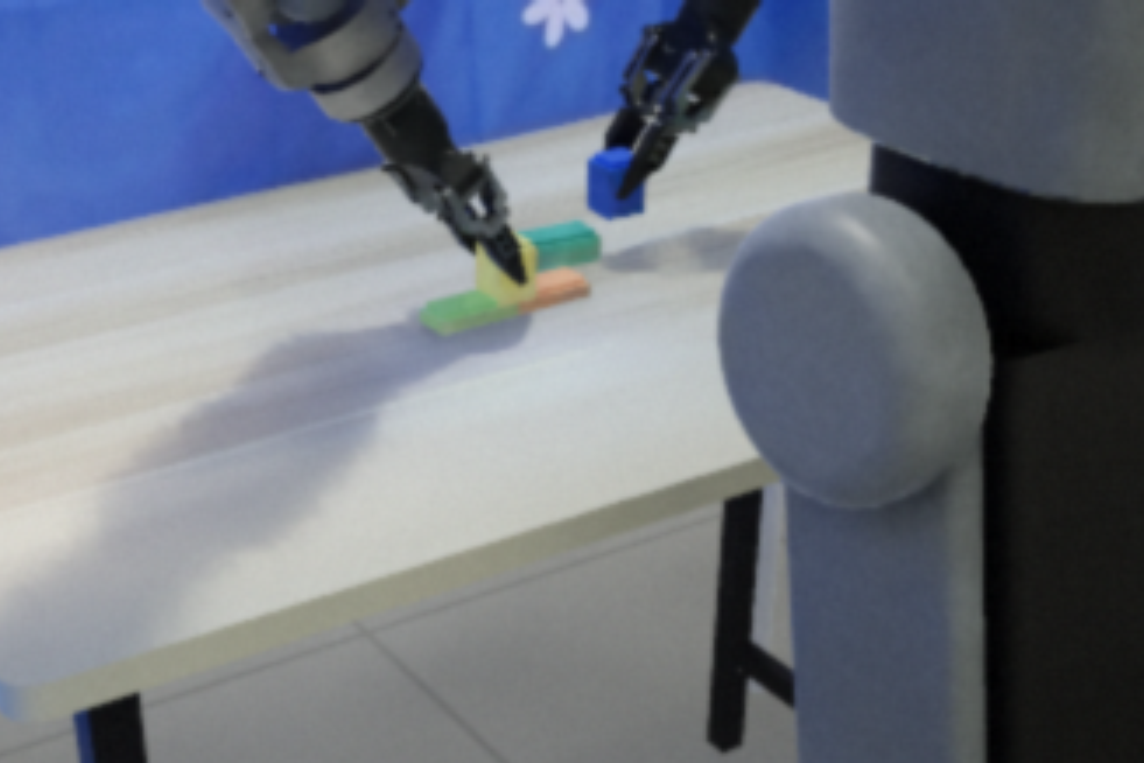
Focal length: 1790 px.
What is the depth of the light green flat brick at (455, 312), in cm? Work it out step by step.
Actual size ≈ 5.5 cm
Endpoints: (421, 321), (496, 303)
Apparent size = √((496 - 421)² + (321 - 303)²) = 77 px
Depth = focal length × actual size / apparent size = 1790 × 5.5 / 77 = 127.9 cm
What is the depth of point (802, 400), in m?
0.812
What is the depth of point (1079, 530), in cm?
82.3
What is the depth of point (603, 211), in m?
1.326
